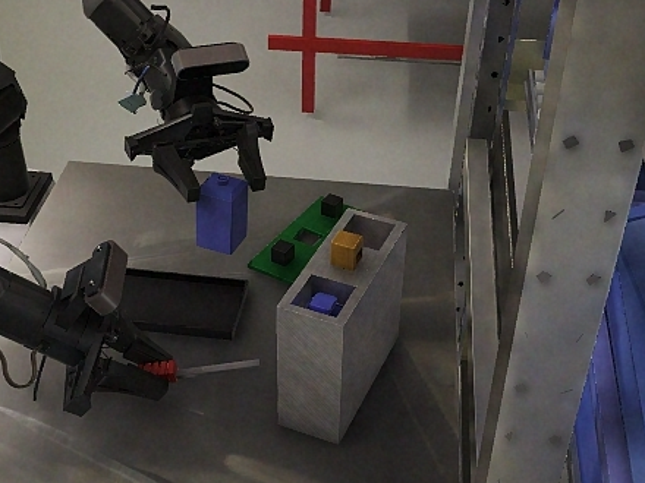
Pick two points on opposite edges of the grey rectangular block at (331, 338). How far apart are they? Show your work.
Physical span ≈ 22.9 cm
Opposite edges: (300, 431), (373, 215)
Apparent span = √((373 − 300)² + (431 − 215)²) = 228 px
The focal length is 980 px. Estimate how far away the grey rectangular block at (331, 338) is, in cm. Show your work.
Distance from the camera = focal length × physical span ÷ apparent span = 980 × 22.9 ÷ 228 = 98.4 cm
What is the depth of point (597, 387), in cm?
79.5
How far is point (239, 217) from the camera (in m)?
1.039
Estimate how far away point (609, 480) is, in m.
0.733
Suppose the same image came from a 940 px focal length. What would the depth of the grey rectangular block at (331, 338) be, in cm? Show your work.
Distance from the camera = focal length × physical span ÷ apparent span = 940 × 22.9 ÷ 228 = 94.4 cm
